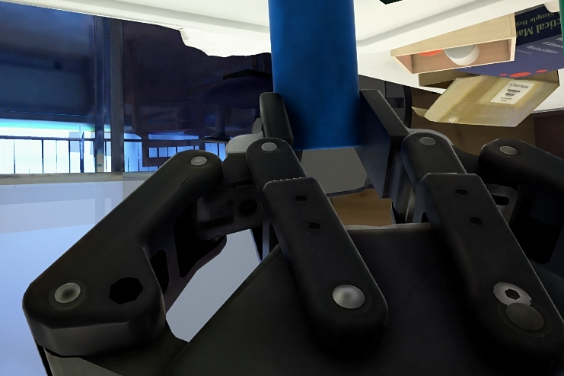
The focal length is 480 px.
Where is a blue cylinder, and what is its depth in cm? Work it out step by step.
Position in the image: (329, 55)
Opposite edges: (271, 58), (356, 52)
Apparent span = sqrt((356 - 271)^2 + (58 - 52)^2) = 85 px
Real span: about 2.8 cm
Distance = focal length * real span / apparent span = 480 * 2.8 / 85 = 15.8 cm
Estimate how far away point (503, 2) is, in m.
0.226
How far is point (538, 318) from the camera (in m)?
0.069
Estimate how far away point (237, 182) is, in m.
0.120
